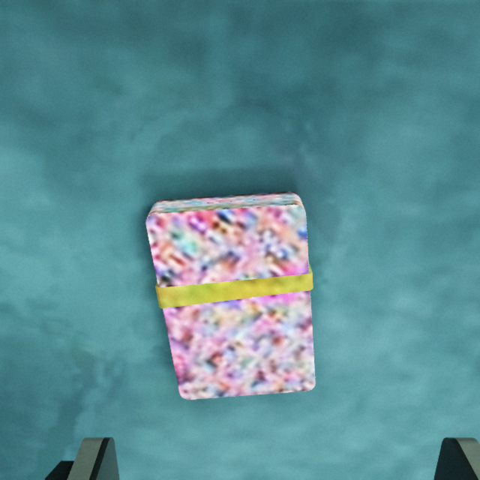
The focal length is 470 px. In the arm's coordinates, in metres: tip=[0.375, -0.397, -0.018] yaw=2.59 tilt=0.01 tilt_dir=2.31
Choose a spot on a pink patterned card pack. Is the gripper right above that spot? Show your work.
Pink patterned card pack: pixel (209, 271)
Going straight down, the gripper lands at: (263, 325)
Offset right in the picture ≈ -0.021 m
Offset up in the picture ≈ 0.024 m
Picture right, in the arm's axes = (cos(yaw), sin(yaw)) = (cos(2.59), sin(2.59)) = (-0.852, 0.524)
Picture up, in the arm's axes = (-sin(yaw), cos(yaw)) = (-0.524, -0.852)
Move = offset right × picture right + offset up × picture up = -0.021 × (-0.852, 0.524) + 0.024 × (-0.524, -0.852) = (0.005, -0.031) m
New position = tip + move = (0.375, -0.397) + (0.005, -0.031) = (0.380, -0.428) m
Length of the move = √(0.005² + (-0.031)²) = 0.031 m
Lined up (within 0.02 m)? 0.031 ≥ 0.02, so no
